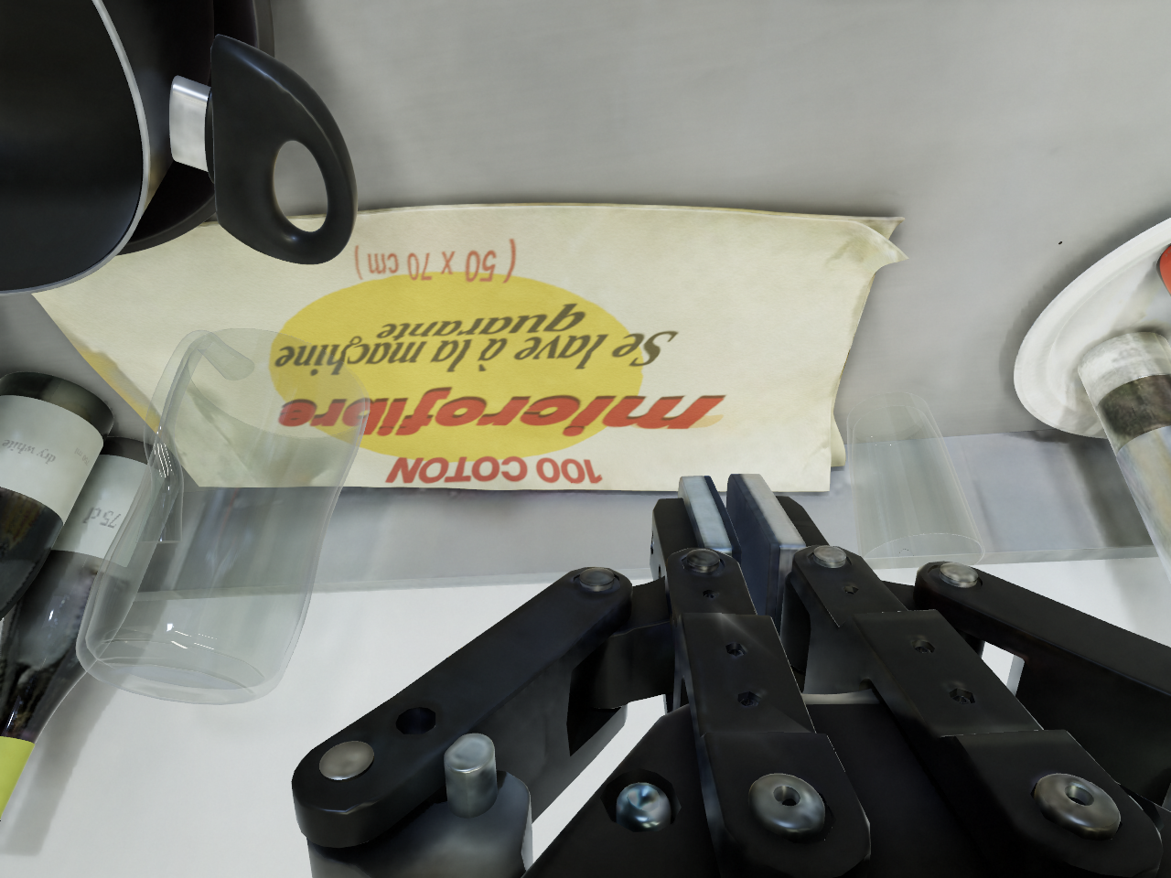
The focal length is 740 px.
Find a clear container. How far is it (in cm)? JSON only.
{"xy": [158, 604], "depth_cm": 38.4}
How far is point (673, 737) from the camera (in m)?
0.09
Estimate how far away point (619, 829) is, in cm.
7.4
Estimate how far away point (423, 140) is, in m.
0.37
